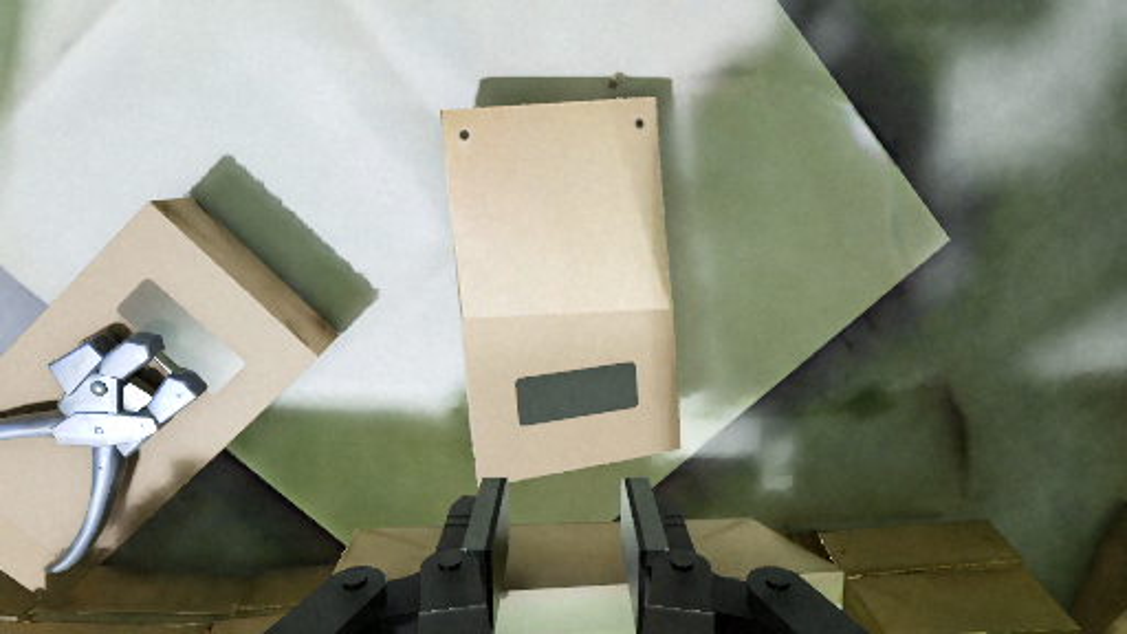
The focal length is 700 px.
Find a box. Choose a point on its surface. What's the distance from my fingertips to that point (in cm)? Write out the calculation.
Where the fingertips would meet: pixel (565, 520), depth ≈ 18.5 cm
Box: pixel (932, 553), depth ≈ 48.5 cm
Ahead = object depth − fingertip depth = 48.5 − 18.5 = 30.0 cm
Right of the fingertips ≈ 25.5 cm
Down from the fingertips ≈ 11.0 cm
Distance = √(ahead² + right² + down²) = √(30.0² + 25.5² + 11.0²) = 40.9 cm
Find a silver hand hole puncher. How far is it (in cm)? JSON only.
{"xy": [128, 412], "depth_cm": 41.9}
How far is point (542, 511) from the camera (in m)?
0.543
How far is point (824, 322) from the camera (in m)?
0.516
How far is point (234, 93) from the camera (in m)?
0.445
